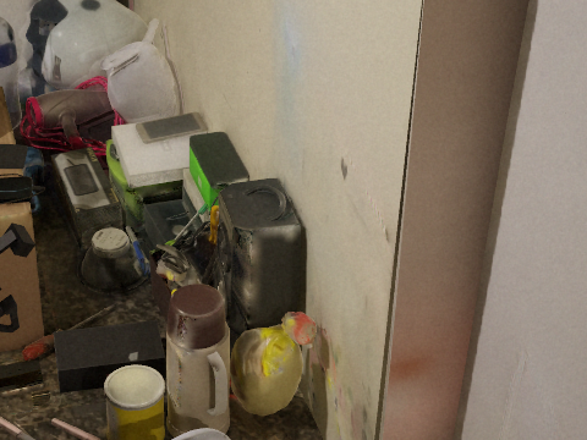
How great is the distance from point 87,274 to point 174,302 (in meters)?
0.49

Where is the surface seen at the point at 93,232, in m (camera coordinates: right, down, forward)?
(-0.397, 0.026, 2.586)

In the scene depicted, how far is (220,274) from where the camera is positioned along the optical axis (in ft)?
7.48

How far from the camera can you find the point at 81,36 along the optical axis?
2.94 metres

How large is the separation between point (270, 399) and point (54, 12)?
4.205 ft

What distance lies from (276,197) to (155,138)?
20.98 inches

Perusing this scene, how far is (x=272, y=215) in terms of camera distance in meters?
2.16

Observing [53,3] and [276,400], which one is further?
[53,3]

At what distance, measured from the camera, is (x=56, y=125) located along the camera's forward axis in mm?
2886

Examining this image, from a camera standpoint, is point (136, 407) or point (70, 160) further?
point (70, 160)

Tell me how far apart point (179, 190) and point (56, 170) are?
0.859 ft

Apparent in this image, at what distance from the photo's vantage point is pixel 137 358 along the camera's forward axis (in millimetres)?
2277

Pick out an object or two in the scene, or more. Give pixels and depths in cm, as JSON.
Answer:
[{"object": "white box", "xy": [158, 154], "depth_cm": 263.0}, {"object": "pink knife", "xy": [80, 433], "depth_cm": 219.1}]

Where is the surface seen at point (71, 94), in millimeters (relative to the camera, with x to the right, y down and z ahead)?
(-494, -279, 2897)

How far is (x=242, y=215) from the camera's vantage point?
215.7 cm

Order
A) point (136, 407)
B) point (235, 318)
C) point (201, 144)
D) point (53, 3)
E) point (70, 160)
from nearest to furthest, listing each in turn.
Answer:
point (136, 407)
point (235, 318)
point (201, 144)
point (70, 160)
point (53, 3)

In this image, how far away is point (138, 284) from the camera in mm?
2514

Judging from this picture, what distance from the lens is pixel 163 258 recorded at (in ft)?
7.74
